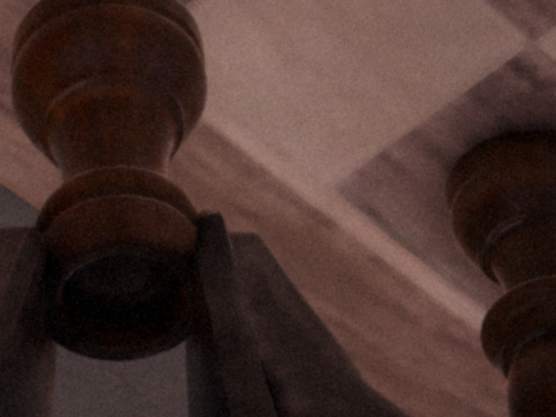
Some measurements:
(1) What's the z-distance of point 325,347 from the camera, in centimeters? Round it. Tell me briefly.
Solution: Somewhere near 12 cm.
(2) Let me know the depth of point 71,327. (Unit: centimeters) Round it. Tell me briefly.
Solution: About 14 cm.
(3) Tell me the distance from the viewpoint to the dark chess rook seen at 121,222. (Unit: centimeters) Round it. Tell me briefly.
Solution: It's roughly 14 cm from the lens.
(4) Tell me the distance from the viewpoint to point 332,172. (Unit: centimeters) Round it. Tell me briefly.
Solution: Roughly 21 cm from the viewpoint.
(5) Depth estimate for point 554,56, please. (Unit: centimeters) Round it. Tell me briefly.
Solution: 20 cm from the camera.
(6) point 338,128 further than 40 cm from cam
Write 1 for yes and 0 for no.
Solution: 0
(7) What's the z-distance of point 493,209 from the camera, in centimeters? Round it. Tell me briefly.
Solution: The depth is 21 cm.
